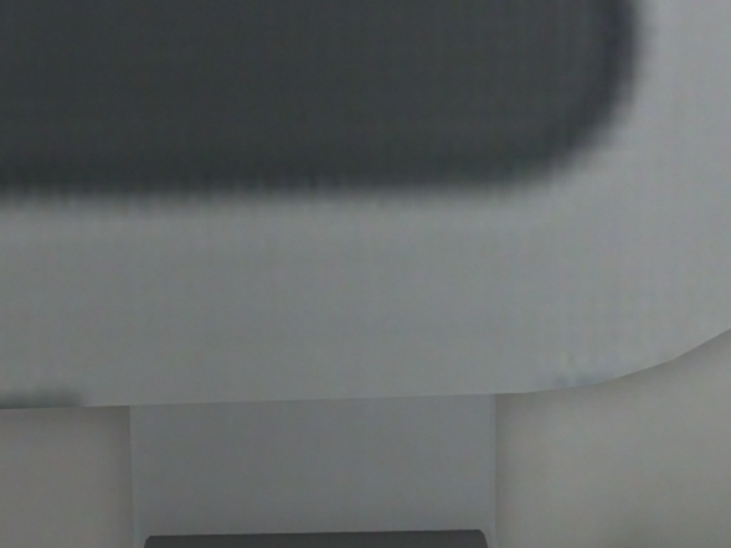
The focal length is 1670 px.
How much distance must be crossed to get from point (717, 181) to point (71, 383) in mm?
45

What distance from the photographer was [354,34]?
107 millimetres

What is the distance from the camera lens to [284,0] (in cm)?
10.6

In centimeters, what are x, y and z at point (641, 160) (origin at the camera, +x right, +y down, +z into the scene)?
(1.8, -0.7, 10.9)

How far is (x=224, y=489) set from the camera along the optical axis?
0.371 ft

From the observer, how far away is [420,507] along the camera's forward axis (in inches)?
4.49

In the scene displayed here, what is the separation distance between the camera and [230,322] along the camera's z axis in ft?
0.363

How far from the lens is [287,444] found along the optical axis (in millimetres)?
113

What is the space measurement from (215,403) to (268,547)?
0.033 feet

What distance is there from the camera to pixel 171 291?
0.110m

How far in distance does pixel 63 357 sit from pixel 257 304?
0.53 inches

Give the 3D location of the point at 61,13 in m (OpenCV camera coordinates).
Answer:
(-0.019, -0.017, 0.106)

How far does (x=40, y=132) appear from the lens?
107 mm

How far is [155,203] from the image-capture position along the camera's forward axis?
0.356ft

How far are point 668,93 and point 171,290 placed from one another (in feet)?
0.115

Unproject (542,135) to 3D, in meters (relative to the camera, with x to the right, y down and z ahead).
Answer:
(0.012, -0.009, 0.109)
